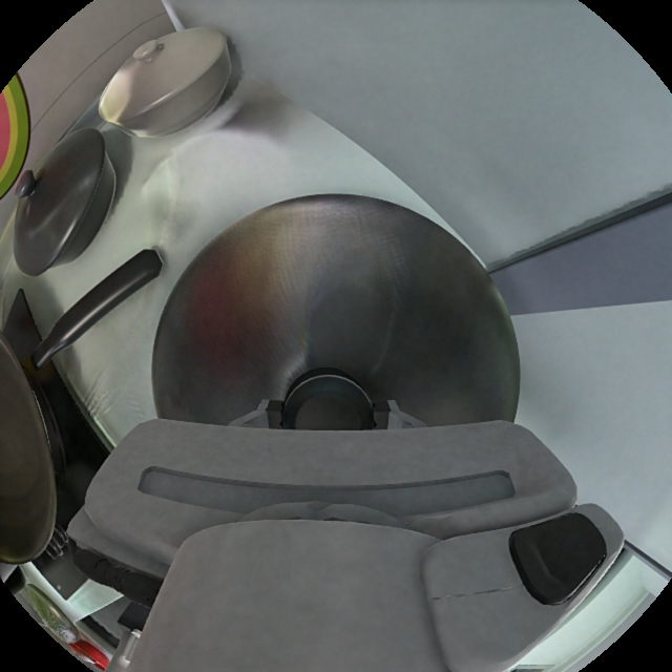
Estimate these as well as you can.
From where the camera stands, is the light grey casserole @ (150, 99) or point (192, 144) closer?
The light grey casserole @ (150, 99)
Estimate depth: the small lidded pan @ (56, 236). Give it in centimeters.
About 19.9 cm
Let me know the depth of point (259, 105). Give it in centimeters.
About 26.8 cm
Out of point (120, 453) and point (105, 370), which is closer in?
Point (120, 453)
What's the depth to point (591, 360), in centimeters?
About 20.7 cm
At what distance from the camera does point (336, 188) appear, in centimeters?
About 26.9 cm
